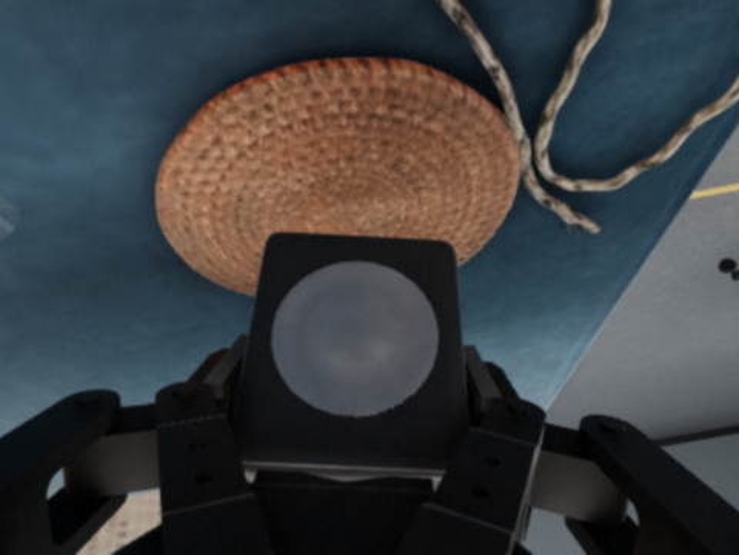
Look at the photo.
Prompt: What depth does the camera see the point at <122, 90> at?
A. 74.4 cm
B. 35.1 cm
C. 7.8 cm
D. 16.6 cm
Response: D

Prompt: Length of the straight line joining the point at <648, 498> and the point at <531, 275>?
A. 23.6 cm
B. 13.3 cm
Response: A

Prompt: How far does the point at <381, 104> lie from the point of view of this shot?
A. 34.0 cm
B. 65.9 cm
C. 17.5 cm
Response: C

